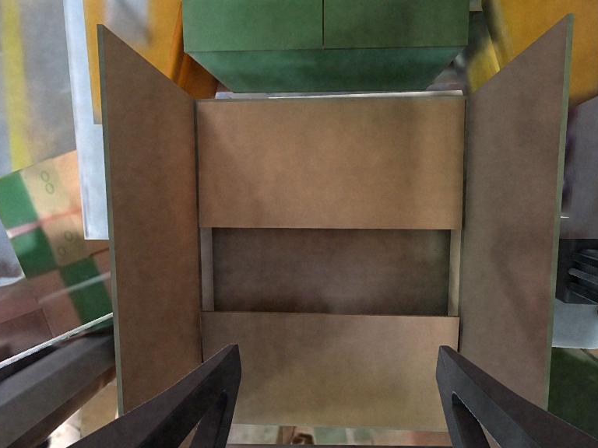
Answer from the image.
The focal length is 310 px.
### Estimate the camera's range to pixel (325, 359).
8.7 inches

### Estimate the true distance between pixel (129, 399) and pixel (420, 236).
7.7 inches

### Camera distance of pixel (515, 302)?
5.5 inches

